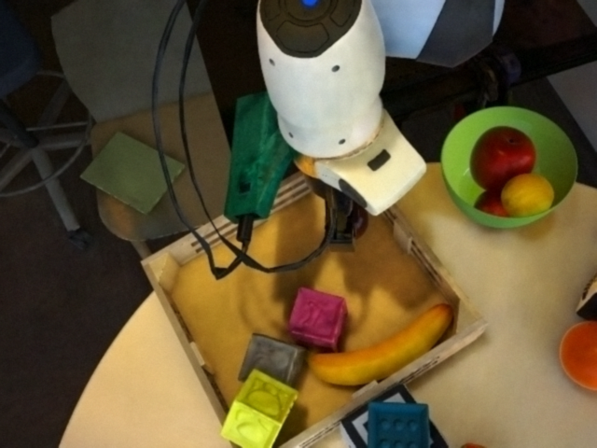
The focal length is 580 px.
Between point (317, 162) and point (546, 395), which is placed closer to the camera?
point (317, 162)

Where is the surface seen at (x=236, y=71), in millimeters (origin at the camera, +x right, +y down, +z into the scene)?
(-99, -243, 933)

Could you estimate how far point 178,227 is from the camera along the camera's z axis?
151.1 cm

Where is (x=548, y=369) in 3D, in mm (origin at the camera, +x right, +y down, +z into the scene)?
(278, 161, 649)

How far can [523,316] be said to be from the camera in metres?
0.678

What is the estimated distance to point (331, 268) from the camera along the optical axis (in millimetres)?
727

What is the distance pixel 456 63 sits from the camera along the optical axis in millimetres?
470

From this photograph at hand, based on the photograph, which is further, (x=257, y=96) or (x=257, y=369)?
(x=257, y=369)

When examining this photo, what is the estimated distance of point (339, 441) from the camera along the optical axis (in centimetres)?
64.4

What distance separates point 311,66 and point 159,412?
0.469m

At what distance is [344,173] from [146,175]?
117.8 centimetres

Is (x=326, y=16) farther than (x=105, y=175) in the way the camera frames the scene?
No

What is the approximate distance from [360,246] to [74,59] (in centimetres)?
108.3

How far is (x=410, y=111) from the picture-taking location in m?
0.865

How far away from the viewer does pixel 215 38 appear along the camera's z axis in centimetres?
96.8

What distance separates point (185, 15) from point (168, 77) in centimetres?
21.7

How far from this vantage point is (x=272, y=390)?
59.9 centimetres
